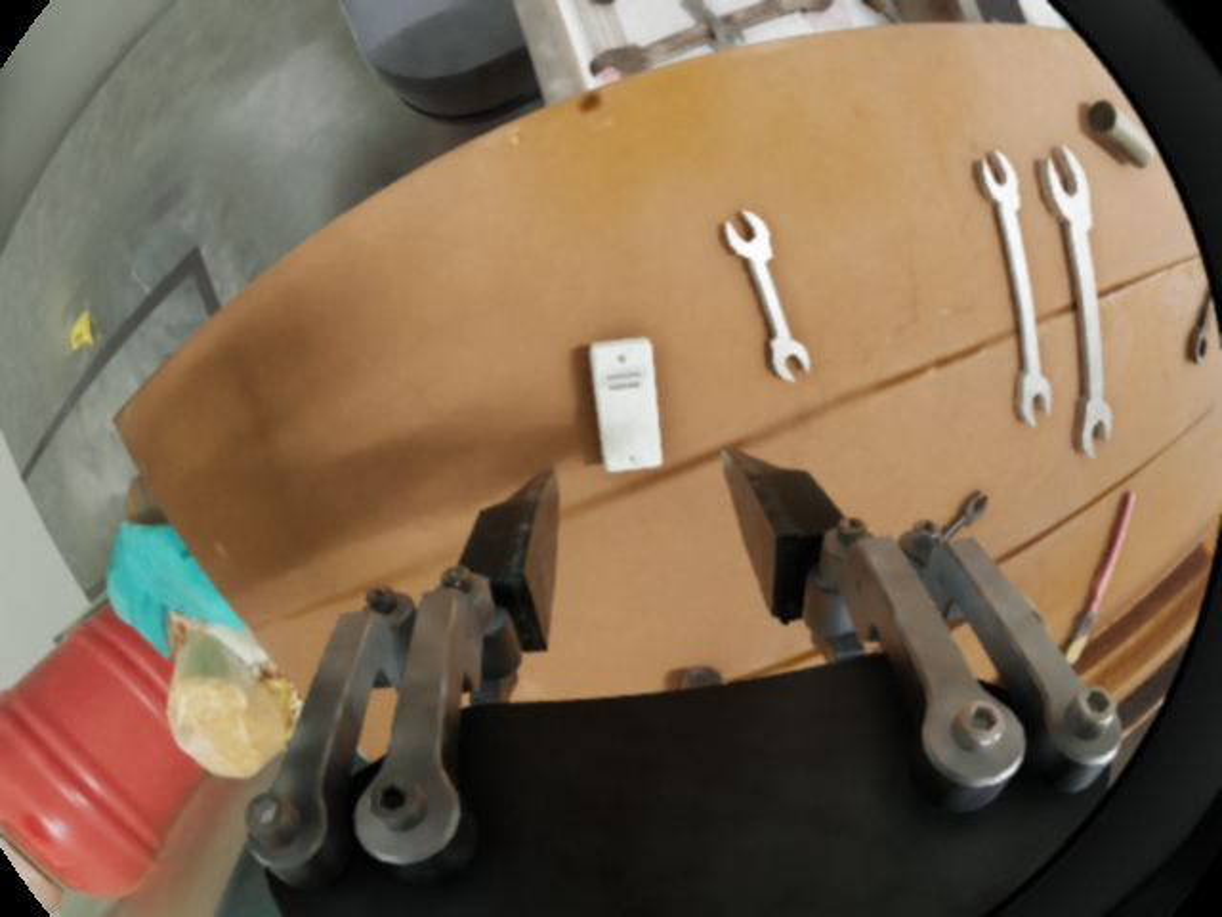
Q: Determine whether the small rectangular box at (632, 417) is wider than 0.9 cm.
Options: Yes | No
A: Yes
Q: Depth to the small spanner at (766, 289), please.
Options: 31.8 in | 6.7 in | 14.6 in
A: 6.7 in
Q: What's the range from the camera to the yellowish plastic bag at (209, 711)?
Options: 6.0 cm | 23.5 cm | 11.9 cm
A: 23.5 cm
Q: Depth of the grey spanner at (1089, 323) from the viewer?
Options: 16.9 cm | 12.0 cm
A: 16.9 cm
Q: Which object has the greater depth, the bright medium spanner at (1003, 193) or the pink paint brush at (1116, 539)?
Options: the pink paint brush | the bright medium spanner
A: the pink paint brush
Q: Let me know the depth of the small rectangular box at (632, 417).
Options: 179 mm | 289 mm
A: 179 mm
